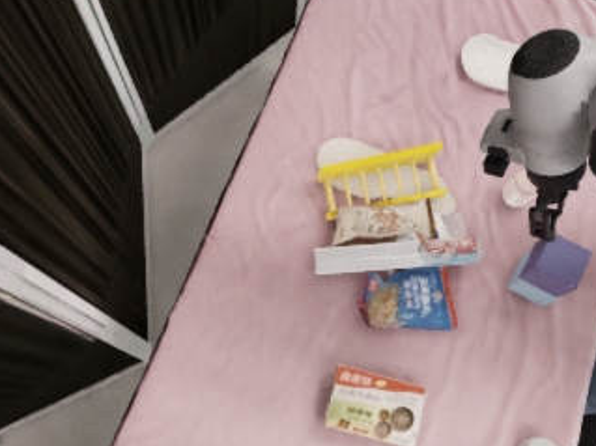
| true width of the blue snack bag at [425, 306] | 10.0 cm |
